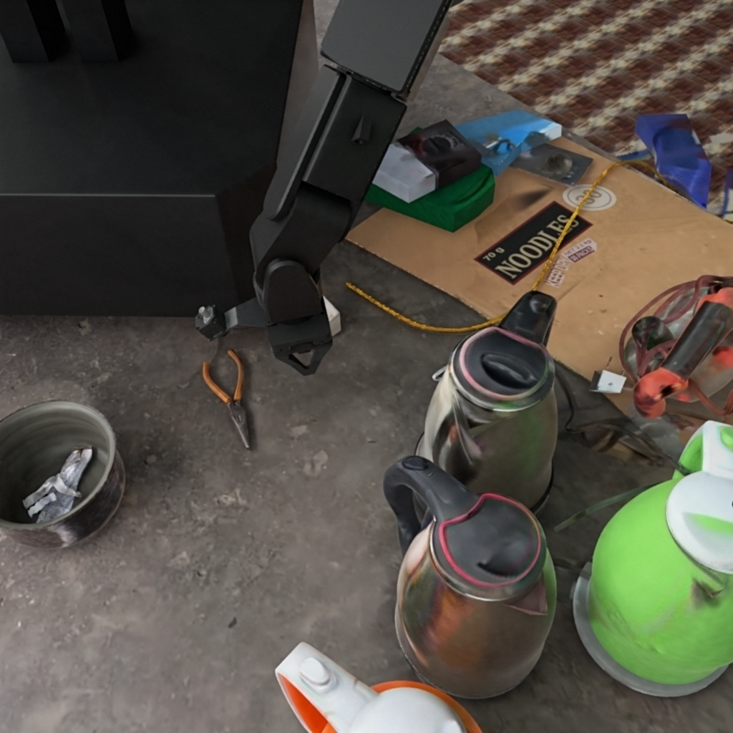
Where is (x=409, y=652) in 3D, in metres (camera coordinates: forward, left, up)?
(0.803, -0.042, -0.284)

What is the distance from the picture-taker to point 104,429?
92.1cm

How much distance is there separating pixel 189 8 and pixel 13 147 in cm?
35.1

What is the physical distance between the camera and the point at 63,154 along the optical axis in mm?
955

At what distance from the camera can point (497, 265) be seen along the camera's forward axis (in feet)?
3.843

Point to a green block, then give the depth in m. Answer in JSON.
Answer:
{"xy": [428, 207], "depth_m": 1.202}

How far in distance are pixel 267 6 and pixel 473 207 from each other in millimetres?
412

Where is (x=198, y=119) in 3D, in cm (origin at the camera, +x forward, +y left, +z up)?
(99.1, 20.6, 30.3)

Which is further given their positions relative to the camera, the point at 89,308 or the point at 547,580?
the point at 89,308

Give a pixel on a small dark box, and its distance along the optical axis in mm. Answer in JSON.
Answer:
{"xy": [444, 140], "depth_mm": 1236}

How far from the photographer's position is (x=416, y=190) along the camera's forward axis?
1189mm

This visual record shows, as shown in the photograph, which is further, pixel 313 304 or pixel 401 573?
pixel 313 304

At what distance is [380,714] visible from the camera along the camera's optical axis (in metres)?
0.593

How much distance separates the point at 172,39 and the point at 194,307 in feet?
1.225

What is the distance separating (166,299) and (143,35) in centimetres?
37.7

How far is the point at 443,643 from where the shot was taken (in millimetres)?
722

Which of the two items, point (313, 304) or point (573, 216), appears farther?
point (573, 216)

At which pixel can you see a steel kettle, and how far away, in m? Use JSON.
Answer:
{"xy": [491, 641], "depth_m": 0.702}

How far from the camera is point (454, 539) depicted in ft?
2.263

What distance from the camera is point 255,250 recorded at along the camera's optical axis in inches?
31.51
